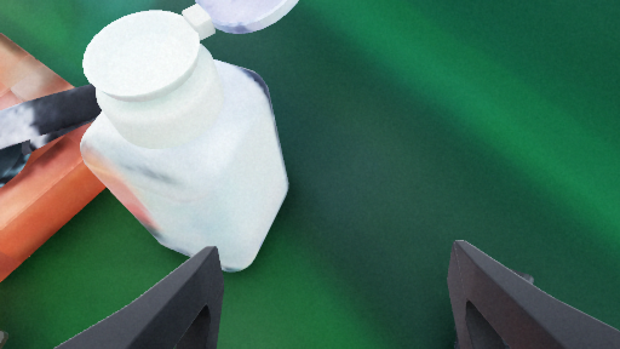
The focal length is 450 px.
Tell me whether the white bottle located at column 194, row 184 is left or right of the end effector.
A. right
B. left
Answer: B
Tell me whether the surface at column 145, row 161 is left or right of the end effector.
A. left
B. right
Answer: A
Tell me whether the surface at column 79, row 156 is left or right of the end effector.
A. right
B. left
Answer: B
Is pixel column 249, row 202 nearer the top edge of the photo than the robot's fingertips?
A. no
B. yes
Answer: B
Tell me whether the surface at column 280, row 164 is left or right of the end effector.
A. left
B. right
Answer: A
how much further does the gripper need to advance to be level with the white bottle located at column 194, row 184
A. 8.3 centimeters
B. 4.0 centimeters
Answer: B
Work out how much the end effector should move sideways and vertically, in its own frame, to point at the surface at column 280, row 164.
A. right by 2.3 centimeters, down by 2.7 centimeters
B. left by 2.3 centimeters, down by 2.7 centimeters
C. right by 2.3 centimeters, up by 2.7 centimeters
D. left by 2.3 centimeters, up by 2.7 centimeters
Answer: B
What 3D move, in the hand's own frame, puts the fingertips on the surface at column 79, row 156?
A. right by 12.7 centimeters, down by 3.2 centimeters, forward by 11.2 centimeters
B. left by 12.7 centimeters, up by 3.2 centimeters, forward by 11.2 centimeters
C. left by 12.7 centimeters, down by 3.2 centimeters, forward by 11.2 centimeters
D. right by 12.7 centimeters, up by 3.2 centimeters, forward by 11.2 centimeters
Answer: C
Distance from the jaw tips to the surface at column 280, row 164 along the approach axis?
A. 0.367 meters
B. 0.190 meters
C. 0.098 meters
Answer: C
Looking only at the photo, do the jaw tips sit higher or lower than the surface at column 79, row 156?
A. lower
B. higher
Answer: A
